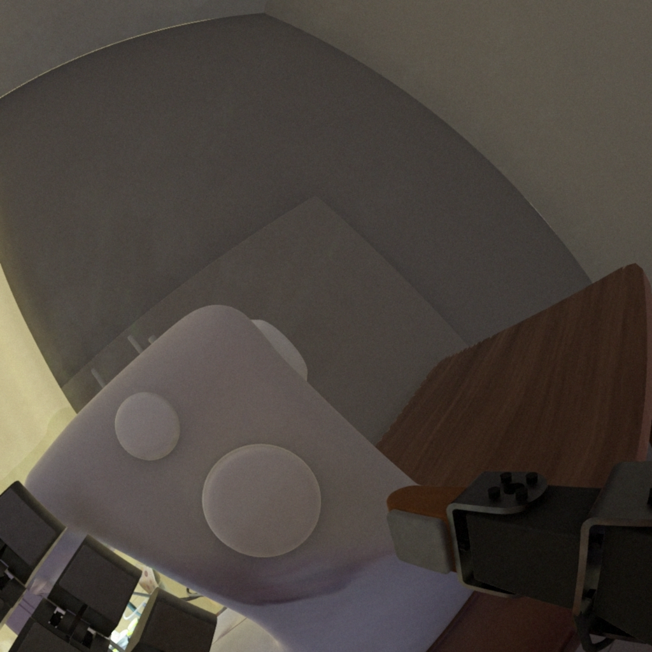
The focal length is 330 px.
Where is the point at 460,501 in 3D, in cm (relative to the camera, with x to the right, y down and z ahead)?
(3.8, 4.9, 7.8)

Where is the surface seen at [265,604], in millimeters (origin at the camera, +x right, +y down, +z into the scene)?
(-34, 156, 134)

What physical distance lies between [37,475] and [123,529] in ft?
0.21

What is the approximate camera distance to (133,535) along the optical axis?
128mm

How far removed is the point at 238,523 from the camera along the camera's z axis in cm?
14.1

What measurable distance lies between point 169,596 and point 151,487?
0.06m

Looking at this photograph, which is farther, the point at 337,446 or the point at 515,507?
the point at 337,446

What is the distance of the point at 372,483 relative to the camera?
175 mm

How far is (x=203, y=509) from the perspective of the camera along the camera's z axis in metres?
0.14

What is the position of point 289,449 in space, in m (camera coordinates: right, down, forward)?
(-0.020, 0.068, 0.170)

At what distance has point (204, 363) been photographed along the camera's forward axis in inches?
6.66

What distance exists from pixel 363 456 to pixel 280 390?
63mm

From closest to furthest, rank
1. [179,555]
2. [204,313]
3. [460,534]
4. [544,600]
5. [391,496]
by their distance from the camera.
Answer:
[544,600] < [460,534] < [391,496] < [179,555] < [204,313]

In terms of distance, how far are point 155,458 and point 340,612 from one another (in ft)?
0.46

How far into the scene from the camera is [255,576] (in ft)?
0.46

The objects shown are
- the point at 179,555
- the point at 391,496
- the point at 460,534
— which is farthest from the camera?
the point at 179,555

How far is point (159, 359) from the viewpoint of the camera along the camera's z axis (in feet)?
0.54

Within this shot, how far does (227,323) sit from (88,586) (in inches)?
6.06

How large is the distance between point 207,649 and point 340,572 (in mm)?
93

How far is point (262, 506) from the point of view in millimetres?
148

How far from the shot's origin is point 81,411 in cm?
15.2

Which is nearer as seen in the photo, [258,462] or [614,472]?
[614,472]
